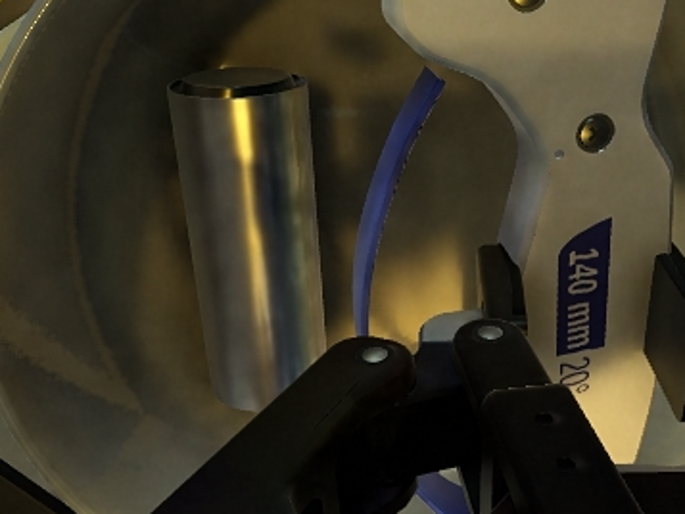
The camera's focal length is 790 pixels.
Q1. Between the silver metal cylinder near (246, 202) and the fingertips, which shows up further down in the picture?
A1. the fingertips

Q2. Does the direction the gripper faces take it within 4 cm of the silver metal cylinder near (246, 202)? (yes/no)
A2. no

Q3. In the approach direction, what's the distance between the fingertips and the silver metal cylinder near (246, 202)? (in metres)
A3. 0.011

